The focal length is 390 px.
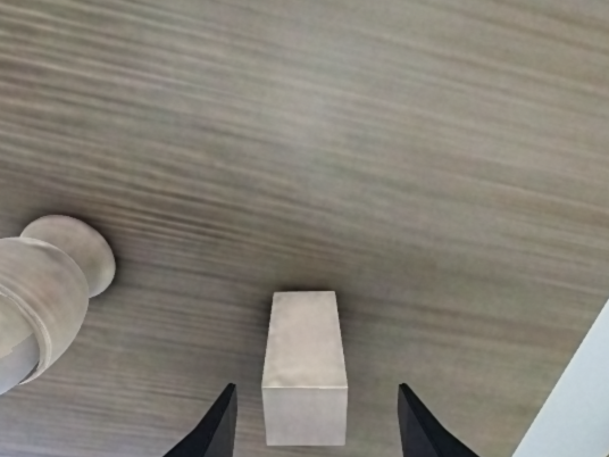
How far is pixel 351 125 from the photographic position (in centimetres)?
15.6

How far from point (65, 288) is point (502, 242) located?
7.00 inches

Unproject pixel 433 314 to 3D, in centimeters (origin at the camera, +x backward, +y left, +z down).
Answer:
(-18.8, -6.5, 4.4)

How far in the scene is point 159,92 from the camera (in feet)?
0.496

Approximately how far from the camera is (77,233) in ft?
0.537

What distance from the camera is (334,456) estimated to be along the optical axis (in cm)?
22.7

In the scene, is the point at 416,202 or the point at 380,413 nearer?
the point at 416,202

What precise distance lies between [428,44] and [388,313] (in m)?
0.115

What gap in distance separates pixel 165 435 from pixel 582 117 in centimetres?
26.1

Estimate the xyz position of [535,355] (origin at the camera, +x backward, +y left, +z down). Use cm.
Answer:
(-19.8, -12.3, 6.8)

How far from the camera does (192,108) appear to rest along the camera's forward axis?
15.3 centimetres

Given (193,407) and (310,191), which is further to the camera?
(193,407)

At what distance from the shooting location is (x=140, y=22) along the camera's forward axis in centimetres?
14.3

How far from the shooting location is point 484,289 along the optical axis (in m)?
0.183

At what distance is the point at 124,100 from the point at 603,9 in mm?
174

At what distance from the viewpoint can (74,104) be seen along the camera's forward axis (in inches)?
6.01

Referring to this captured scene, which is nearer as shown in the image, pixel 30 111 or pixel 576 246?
pixel 30 111
